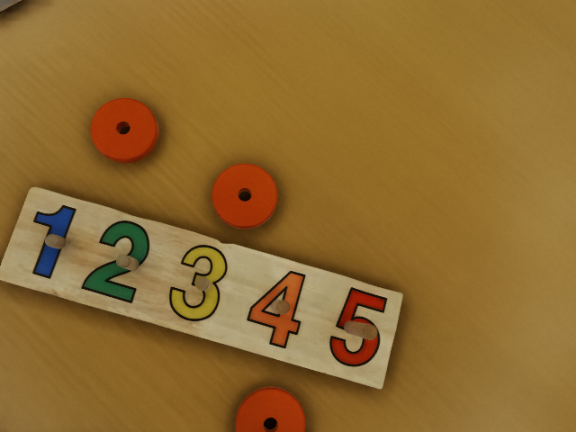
How far from the camera would you say the wooden number peg board located at (x=306, y=299) is, in cm? Number only. 30.1
Where along the depth axis is the orange ring located at (x=131, y=140), counting from the camera, in cm? Number only. 31.2
Does the surface at (x=381, y=15) appear deeper in the image than the surface at (x=276, y=430)? Write 1 for yes and 0 for no. 1
